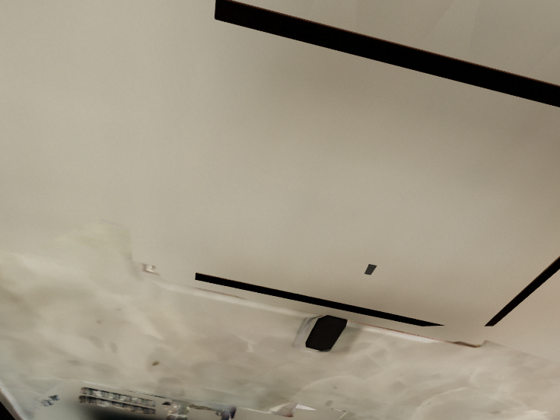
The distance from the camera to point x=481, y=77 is 11.4 inches.
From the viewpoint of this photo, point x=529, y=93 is 11.6 inches away.
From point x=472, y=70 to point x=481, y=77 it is 0.4 inches.
